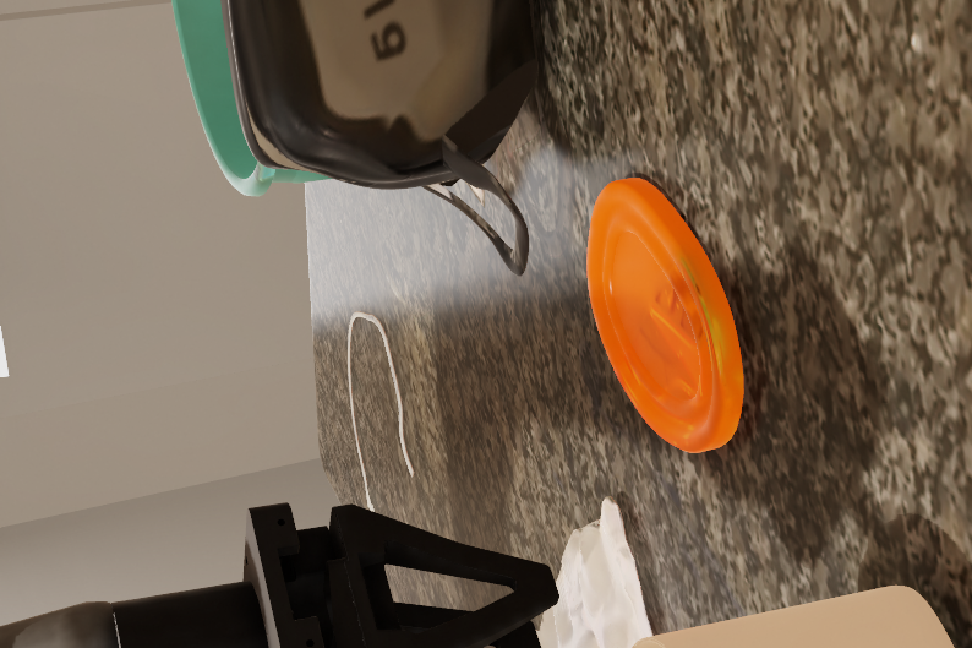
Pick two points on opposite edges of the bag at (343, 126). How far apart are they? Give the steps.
True size ≈ 12.5 cm
Endpoints: (241, 126), (511, 126)
Apparent size = 511 - 241 = 270 px
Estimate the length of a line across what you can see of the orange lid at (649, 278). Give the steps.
True size ≈ 12.3 cm
Endpoints: (617, 180), (707, 450)
Apparent size = √((707 - 617)² + (450 - 180)²) = 285 px
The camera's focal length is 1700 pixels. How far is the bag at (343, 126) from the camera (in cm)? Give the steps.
Depth = focal length · true size / apparent size = 1700 · 12.5 / 270 = 78.7 cm
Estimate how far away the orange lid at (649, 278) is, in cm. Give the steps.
Depth = focal length · true size / apparent size = 1700 · 12.3 / 285 = 73.4 cm
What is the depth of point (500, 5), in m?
0.789
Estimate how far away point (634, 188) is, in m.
0.717
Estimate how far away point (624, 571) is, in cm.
80.2
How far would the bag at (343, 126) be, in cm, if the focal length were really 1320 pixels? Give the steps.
Depth = focal length · true size / apparent size = 1320 · 12.5 / 270 = 61.1 cm
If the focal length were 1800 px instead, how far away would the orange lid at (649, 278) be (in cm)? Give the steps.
Depth = focal length · true size / apparent size = 1800 · 12.3 / 285 = 77.7 cm
